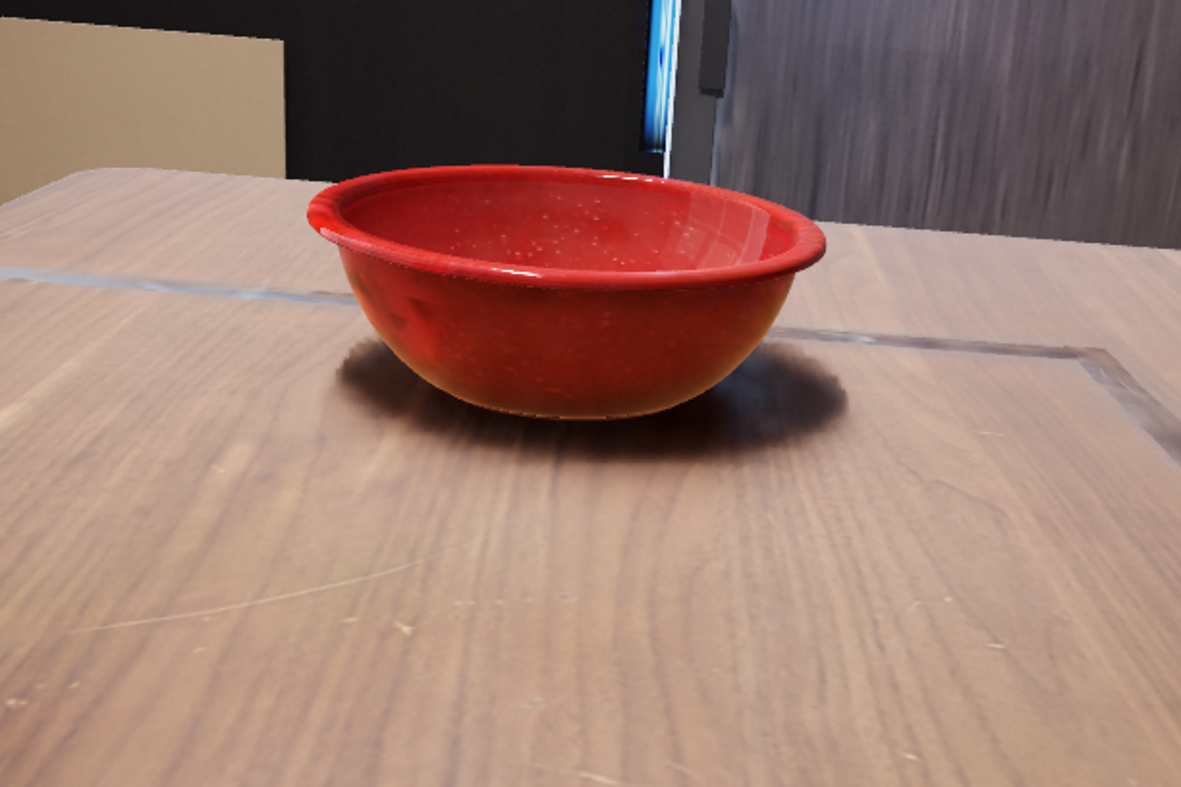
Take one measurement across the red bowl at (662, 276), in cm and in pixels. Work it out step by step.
Real span ≈ 12.9 cm
Edge pixels: (353, 293), (789, 293)
Span in the image = 789 − 353 = 436 px
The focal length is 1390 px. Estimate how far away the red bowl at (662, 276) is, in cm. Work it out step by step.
Depth = focal length × real span / span in the image = 1390 × 12.9 / 436 = 41.1 cm
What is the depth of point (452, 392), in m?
0.421
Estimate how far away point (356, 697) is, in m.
0.269
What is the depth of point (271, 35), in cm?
179.7
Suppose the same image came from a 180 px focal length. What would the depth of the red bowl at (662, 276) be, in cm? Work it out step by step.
Depth = focal length × real span / span in the image = 180 × 12.9 / 436 = 5.3 cm
